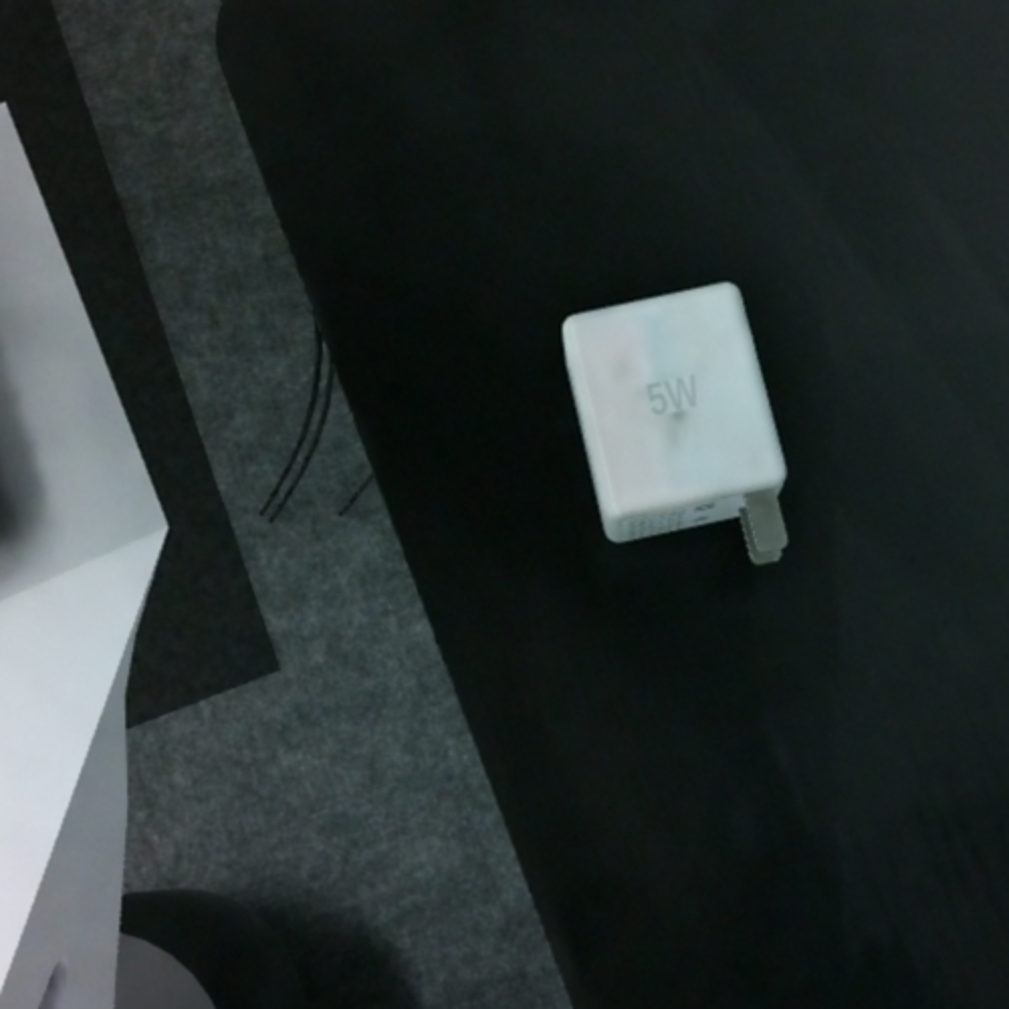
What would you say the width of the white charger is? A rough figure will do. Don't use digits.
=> four centimetres
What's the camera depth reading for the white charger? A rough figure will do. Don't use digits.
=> thirty-one centimetres
